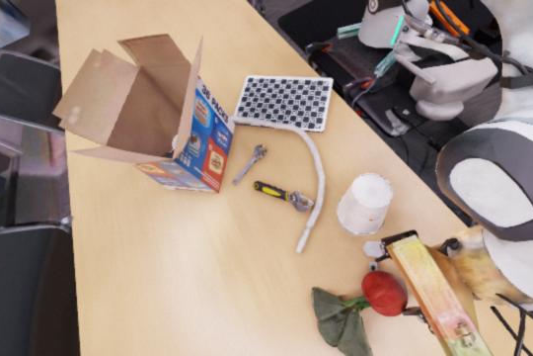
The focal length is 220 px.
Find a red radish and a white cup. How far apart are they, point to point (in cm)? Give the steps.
Red radish: pixel (380, 298), depth ≈ 40.1 cm
White cup: pixel (371, 193), depth ≈ 34.7 cm
Difference in the image plane ≈ 19.8 cm
Depth difference = 40.1 - 34.7 = 5.4 cm
Total distance = √(difference in the image plane² + depth difference²) = √(19.8² + 5.4²) = 20.5 cm
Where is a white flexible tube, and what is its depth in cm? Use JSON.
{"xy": [313, 148], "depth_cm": 61.2}
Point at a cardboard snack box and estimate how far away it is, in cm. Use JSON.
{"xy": [102, 99], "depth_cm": 47.5}
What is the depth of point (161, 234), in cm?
60.5
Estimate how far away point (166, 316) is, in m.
0.517
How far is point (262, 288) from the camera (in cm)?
50.6
